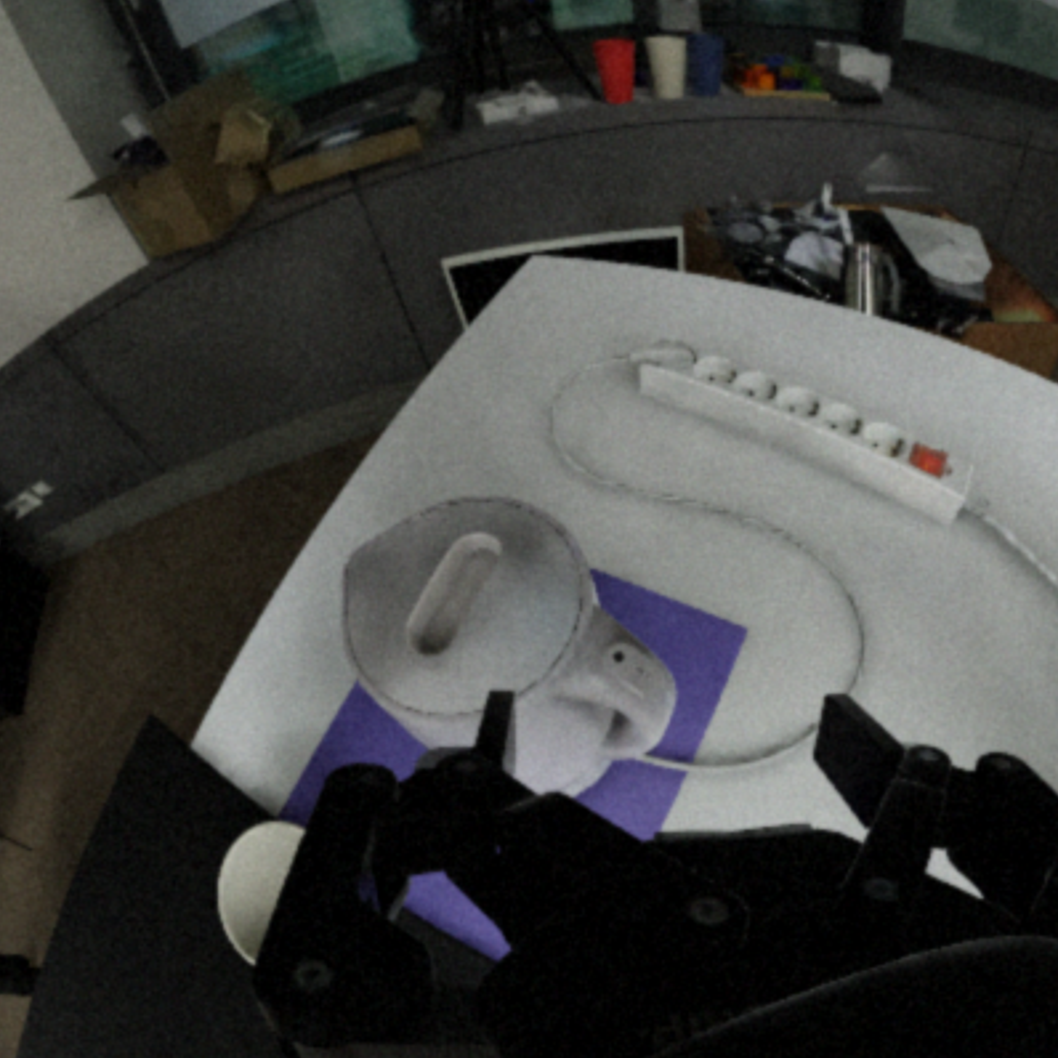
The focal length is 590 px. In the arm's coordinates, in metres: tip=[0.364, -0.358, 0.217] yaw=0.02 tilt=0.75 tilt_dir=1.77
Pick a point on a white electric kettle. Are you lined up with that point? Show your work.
White electric kettle: at (570, 668)
Going straight down, the gripper lands at: (659, 811)
Offset right in the image ~ -0.037 m
Offset up in the image ~ 0.039 m
Image right, in the arm's axes = (cos(yaw), sin(yaw)) = (cos(0.02), sin(0.02)) = (1.000, 0.020)
Image up, in the arm's axes = (-sin(yaw), cos(yaw)) = (-0.020, 1.000)
Move = offset right * image right + offset up * image up = -0.037 * (1.000, 0.020) + 0.039 * (-0.020, 1.000) = (-0.038, 0.038) m
New position = tip + move = (0.364, -0.358) + (-0.038, 0.038) = (0.326, -0.320) m
Length of the move = sqrt((-0.038)**2 + 0.038**2) = 0.054 m
Lined up (within 0.02 m)? 0.054 >= 0.02, so no
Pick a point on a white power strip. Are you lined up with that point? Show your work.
White power strip: at (825, 437)
Going straight down, the gripper lands at: (659, 811)
Offset right in the image ~ 0.163 m
Offset up in the image ~ 0.293 m
Image right, in the arm's axes = (cos(yaw), sin(yaw)) = (cos(0.02), sin(0.02)) = (1.000, 0.020)
Image up, in the arm's axes = (-sin(yaw), cos(yaw)) = (-0.020, 1.000)
Move = offset right * image right + offset up * image up = 0.163 * (1.000, 0.020) + 0.293 * (-0.020, 1.000) = (0.157, 0.296) m
New position = tip + move = (0.364, -0.358) + (0.157, 0.296) = (0.521, -0.062) m
Length of the move = sqrt(0.157**2 + 0.296**2) = 0.335 m
Lined up (within 0.02 m)? 0.335 >= 0.02, so no
